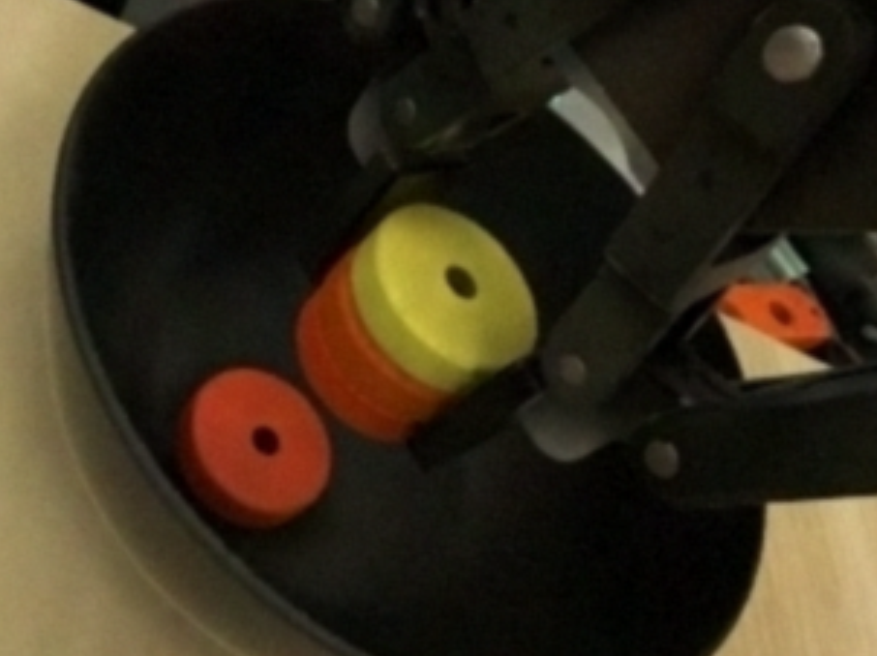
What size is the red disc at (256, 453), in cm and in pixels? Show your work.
Real span ≈ 3.5 cm
Edge pixels: (197, 394), (307, 504)
Span in the image = √((307 - 197)² + (504 - 394)²) = 156 px
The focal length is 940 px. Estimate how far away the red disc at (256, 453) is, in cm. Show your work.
Distance from the camera = focal length × real span / span in the image = 940 × 3.5 / 156 = 21.1 cm
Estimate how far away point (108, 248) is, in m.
0.217
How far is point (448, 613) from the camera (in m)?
0.224
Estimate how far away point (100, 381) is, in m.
0.142
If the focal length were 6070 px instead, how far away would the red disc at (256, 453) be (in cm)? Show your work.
Distance from the camera = focal length × real span / span in the image = 6070 × 3.5 / 156 = 136.2 cm
